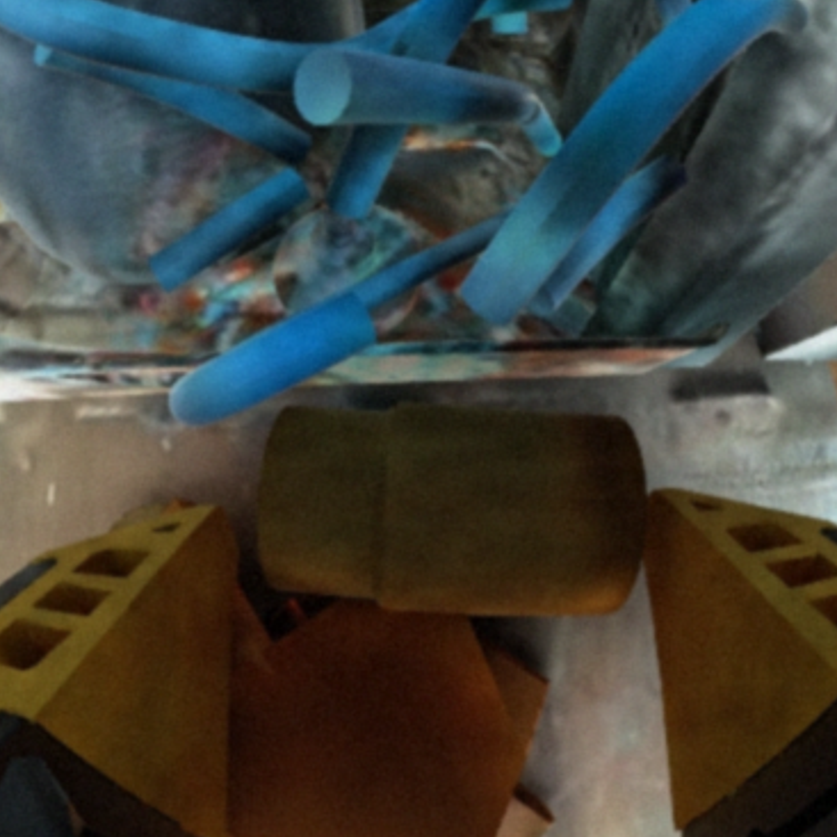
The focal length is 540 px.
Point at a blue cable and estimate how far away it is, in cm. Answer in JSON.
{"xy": [705, 33], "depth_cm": 3.3}
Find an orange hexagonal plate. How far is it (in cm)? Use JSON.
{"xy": [334, 801], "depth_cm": 7.8}
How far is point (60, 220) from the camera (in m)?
0.091
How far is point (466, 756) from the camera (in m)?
0.082
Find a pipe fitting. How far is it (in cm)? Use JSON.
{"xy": [502, 527], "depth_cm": 8.5}
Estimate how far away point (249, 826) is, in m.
0.074
